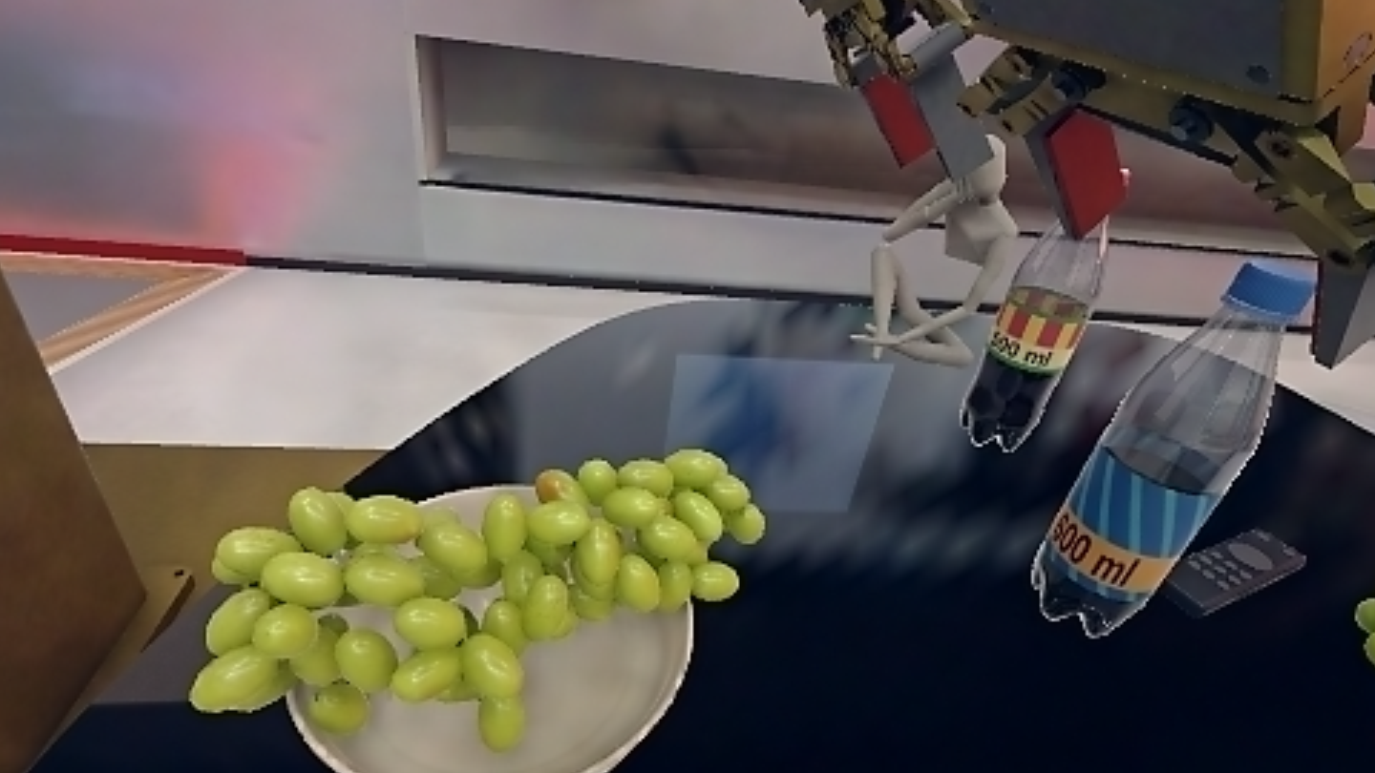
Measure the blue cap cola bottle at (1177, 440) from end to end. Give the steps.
Actual size ≈ 20.7 cm
Edge pixels: (1051, 618), (1269, 312)
Size in pixels = √((1269 − 1051)² + (618 − 312)²) = 376 px
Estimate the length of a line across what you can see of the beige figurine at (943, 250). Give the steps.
Actual size ≈ 13.1 cm
Edge pixels: (885, 230), (1000, 271)
Size in pixels = √((1000 − 885)² + (271 − 230)²) = 122 px
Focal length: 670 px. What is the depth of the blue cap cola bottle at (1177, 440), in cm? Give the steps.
Distance from the camera = focal length × actual size / size in pixels = 670 × 20.7 / 376 = 36.9 cm
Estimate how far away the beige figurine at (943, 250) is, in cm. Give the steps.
Distance from the camera = focal length × actual size / size in pixels = 670 × 13.1 / 122 = 71.9 cm
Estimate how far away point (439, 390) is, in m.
1.260
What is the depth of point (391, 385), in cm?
125.7
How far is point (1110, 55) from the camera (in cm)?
15.2
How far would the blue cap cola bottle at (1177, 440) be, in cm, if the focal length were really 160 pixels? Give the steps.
Distance from the camera = focal length × actual size / size in pixels = 160 × 20.7 / 376 = 8.8 cm
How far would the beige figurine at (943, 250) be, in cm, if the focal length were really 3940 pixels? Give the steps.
Distance from the camera = focal length × actual size / size in pixels = 3940 × 13.1 / 122 = 423.1 cm
